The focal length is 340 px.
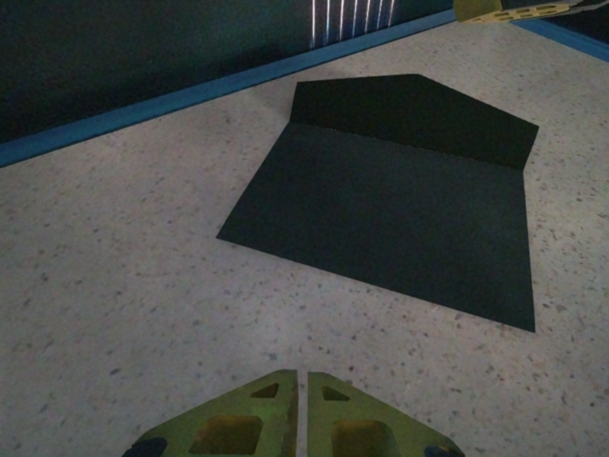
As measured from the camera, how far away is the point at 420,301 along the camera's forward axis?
0.18 meters

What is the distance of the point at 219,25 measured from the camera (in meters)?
0.31

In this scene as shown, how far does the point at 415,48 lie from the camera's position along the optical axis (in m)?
0.36

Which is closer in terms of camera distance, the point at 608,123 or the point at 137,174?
the point at 137,174

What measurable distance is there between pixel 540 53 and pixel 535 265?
0.29m

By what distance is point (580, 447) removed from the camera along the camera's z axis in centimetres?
14.0

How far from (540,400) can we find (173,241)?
0.20 meters

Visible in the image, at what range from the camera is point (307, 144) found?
0.26 m

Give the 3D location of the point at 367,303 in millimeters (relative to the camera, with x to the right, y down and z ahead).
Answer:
(33, 39, 179)

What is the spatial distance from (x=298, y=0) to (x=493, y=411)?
363mm

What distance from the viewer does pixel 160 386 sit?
0.501 ft

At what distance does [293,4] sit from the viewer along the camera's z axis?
13.09 inches

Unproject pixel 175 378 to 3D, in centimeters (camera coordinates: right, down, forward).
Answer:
(-5.8, 6.8, 15.5)

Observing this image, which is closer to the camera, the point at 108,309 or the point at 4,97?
the point at 108,309

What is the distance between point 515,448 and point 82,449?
0.574ft

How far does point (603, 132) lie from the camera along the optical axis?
0.898 ft

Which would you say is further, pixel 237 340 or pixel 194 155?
pixel 194 155

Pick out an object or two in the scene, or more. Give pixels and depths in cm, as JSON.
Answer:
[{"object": "black envelope", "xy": [422, 230], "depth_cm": 20.6}]
